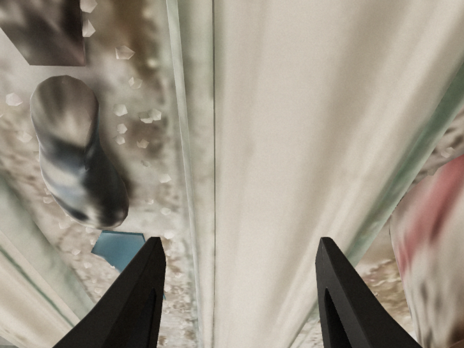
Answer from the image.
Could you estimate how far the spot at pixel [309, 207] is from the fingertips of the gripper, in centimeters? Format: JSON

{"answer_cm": 7.6}

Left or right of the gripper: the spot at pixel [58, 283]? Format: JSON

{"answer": "left"}

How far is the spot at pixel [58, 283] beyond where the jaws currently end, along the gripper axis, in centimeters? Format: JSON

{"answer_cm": 6.8}

